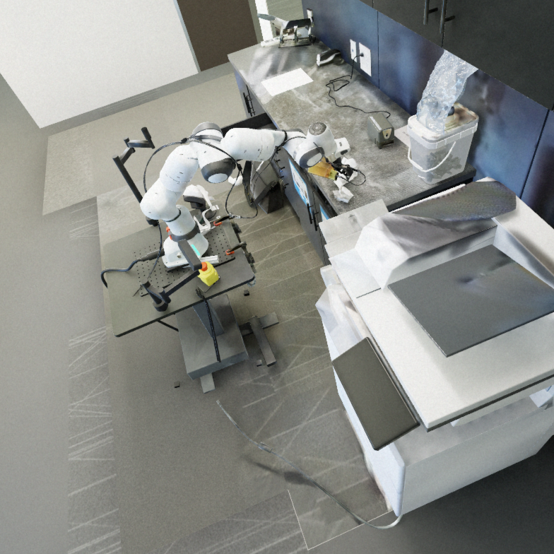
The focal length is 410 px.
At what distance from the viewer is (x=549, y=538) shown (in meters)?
1.653

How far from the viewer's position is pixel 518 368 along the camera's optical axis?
103.0 cm

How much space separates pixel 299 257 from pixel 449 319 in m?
1.845

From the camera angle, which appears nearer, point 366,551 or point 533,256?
point 533,256

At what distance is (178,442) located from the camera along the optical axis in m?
2.194

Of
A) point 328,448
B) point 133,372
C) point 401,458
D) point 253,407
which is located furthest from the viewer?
point 133,372

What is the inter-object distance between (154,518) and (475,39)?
2.266 m

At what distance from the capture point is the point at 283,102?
8.106ft

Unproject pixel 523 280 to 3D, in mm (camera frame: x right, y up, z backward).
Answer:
(632, -9, -1050)

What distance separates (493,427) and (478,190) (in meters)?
0.713

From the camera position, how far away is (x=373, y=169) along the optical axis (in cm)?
192.3

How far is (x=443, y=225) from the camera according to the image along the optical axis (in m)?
1.229

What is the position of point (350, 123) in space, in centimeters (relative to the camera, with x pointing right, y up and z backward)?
(39.2, 82.6, -219.5)

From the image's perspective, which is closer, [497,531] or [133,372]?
[497,531]

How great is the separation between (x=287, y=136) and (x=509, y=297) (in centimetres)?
102.9

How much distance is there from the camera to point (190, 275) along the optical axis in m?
1.633

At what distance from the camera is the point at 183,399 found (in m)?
2.342
